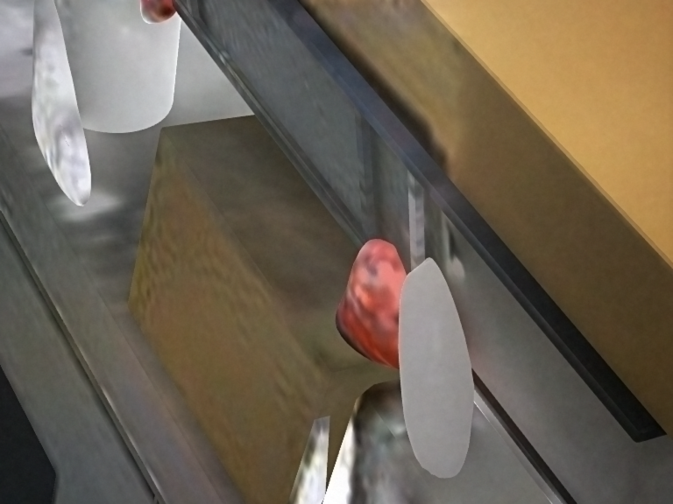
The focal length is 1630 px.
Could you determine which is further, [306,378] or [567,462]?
[306,378]

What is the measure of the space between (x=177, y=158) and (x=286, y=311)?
114 mm

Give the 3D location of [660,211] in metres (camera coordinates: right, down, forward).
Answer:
(0.108, -0.014, 0.542)

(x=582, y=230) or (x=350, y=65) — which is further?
(x=350, y=65)

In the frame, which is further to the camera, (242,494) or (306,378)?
(242,494)

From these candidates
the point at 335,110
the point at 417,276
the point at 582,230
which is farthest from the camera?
the point at 335,110

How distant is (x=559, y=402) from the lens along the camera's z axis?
23.50 inches

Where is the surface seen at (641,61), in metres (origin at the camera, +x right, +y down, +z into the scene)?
(0.115, -0.072, 0.617)

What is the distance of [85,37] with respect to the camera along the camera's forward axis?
0.949 meters

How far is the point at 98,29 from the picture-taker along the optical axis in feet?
3.098

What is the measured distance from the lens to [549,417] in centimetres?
61.2

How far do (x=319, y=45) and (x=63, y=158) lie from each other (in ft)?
0.902

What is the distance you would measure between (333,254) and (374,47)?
131 mm

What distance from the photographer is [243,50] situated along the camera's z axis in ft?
2.570

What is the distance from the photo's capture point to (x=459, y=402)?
641mm

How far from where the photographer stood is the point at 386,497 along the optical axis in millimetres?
679

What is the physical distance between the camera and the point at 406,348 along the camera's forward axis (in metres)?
0.645

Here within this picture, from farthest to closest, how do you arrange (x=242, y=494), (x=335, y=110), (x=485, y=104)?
(x=242, y=494) → (x=335, y=110) → (x=485, y=104)

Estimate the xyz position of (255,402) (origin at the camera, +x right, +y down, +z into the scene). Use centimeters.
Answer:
(-3.8, 7.0, 75.5)

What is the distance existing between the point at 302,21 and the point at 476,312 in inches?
5.81

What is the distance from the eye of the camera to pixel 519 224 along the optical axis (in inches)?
23.05

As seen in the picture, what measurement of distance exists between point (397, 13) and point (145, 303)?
0.277m

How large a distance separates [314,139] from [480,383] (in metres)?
0.147
